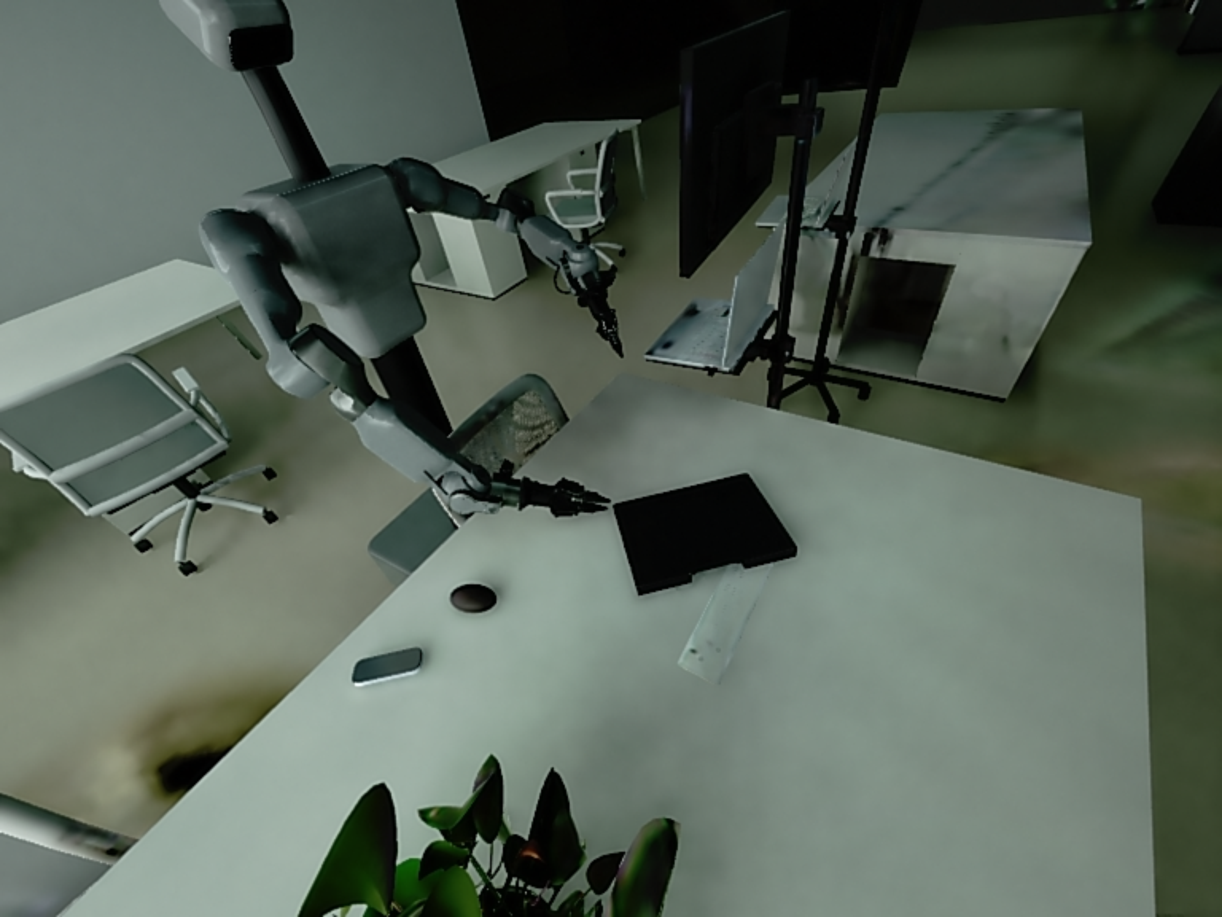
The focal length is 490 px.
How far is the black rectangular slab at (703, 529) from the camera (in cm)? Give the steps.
True span ≈ 32.4 cm
Edge pixels: (625, 550), (774, 512)
Span in the image = √((774 − 625)² + (550 − 512)²) = 154 px
Distance = focal length × true span ÷ span in the image = 490 × 32.4 ÷ 154 = 103.1 cm
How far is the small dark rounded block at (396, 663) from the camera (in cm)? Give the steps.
True span ≈ 12.7 cm
Edge pixels: (351, 674), (422, 658)
Span in the image = √((422 − 351)² + (674 − 658)²) = 73 px
Distance = focal length × true span ÷ span in the image = 490 × 12.7 ÷ 73 = 85.2 cm
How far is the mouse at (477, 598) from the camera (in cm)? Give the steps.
True span ≈ 9.7 cm
Edge pixels: (448, 598), (498, 598)
Span in the image = 498 − 448 = 50 px
Distance = focal length × true span ÷ span in the image = 490 × 9.7 ÷ 50 = 95.1 cm
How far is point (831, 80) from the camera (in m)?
1.689
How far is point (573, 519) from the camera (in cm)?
110.2
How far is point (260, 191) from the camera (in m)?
0.984
